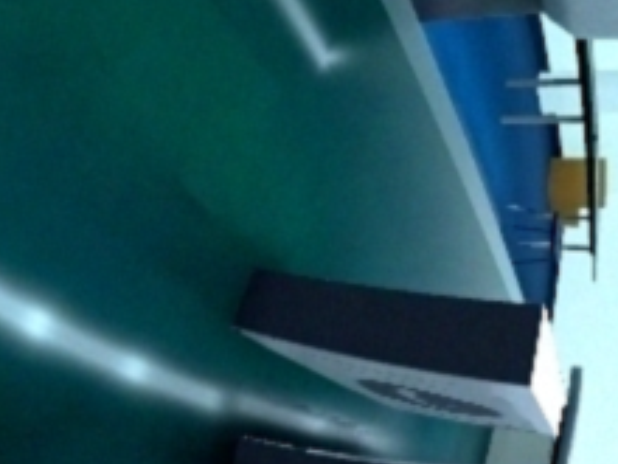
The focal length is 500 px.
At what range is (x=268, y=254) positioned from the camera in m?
0.186

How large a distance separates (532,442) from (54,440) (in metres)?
0.532

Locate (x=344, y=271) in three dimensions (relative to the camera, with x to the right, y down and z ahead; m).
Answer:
(0.016, 0.018, 0.233)

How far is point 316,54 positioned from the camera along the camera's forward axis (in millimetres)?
199

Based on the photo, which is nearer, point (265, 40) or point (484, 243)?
point (265, 40)

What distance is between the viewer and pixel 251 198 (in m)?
0.175

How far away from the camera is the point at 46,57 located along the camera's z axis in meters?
0.105

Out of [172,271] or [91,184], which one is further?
[172,271]

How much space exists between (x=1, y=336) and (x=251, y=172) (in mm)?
100

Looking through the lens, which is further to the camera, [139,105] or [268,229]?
[268,229]

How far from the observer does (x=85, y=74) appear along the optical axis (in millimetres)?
115

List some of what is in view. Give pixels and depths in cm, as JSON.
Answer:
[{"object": "watch box", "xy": [495, 372], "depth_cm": 12.2}]

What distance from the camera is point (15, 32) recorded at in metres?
0.097

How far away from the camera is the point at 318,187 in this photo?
0.210 metres

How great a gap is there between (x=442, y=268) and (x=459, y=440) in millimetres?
198

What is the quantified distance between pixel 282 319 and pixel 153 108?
0.251 ft

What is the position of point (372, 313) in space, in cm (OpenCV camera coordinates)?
(1.8, 2.4, 14.8)

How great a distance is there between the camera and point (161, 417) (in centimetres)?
14.7
